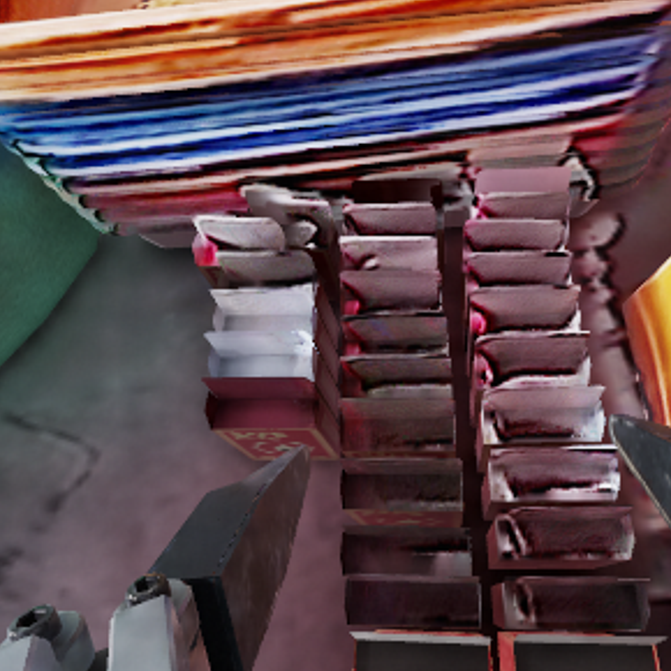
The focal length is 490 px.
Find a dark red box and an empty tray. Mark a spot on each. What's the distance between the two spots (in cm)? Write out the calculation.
Dark red box: pixel (535, 547), depth: about 23.7 cm
Empty tray: pixel (669, 8), depth: about 22.5 cm
Difference across the image: about 25.8 cm
Depth difference = 23.7 - 22.5 = 1.2 cm
Total distance = sqrt(difference across the image^2 + depth difference^2) = sqrt(25.8^2 + 1.2^2) = 25.8 cm
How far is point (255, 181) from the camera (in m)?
0.329
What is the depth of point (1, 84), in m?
0.250
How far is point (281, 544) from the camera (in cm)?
10.1
